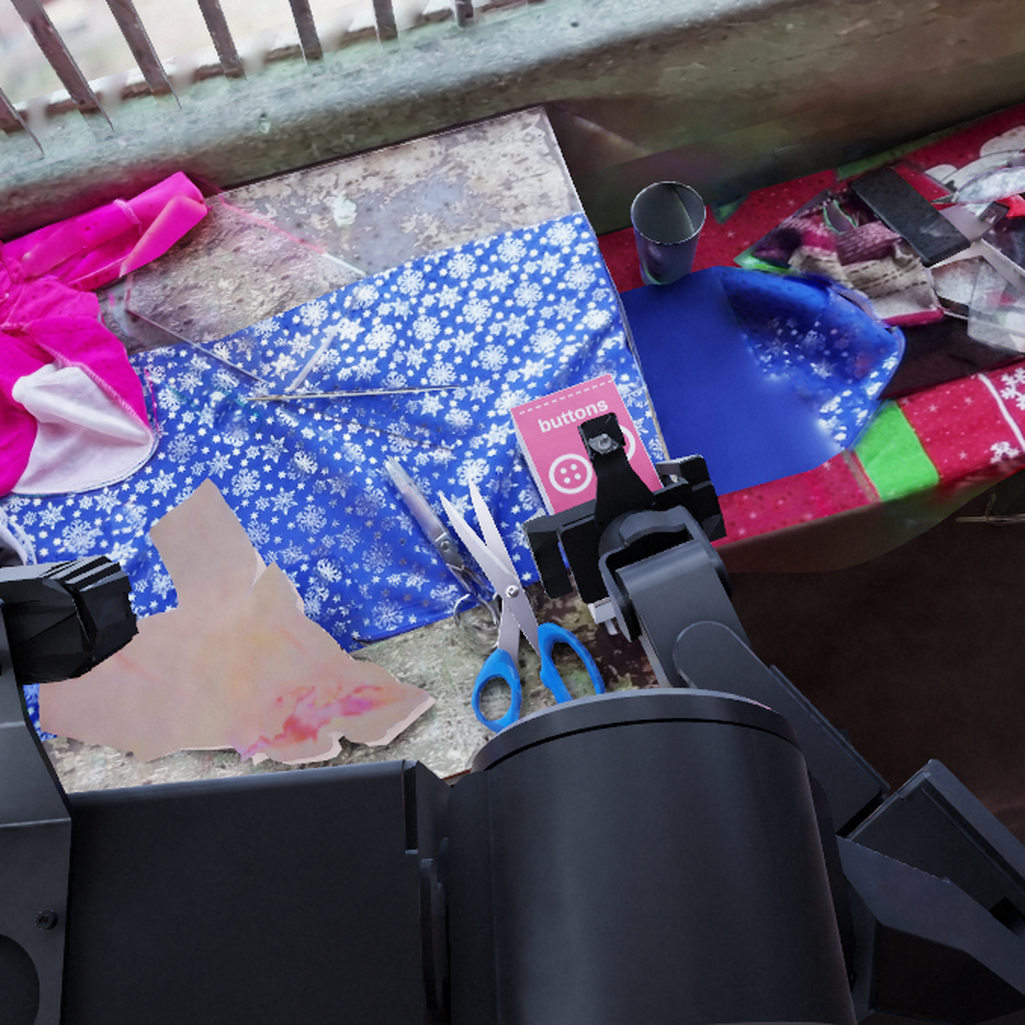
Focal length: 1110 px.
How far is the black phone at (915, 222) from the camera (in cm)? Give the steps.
True span ≈ 13.3 cm
Opposite edges: (868, 175), (950, 256)
Span in the image = √((950 - 868)² + (256 - 175)²) = 115 px
Distance from the camera = focal length × true span / span in the image = 1110 × 13.3 / 115 = 128.4 cm
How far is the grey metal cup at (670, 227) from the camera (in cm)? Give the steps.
True span ≈ 10.3 cm
Opposite edges: (662, 181), (679, 279)
Span in the image = √((679 - 662)² + (279 - 181)²) = 99 px
Distance from the camera = focal length × true span / span in the image = 1110 × 10.3 / 99 = 115.5 cm
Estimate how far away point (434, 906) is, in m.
0.33
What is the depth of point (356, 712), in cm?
85.9
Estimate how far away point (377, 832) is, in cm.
33.4
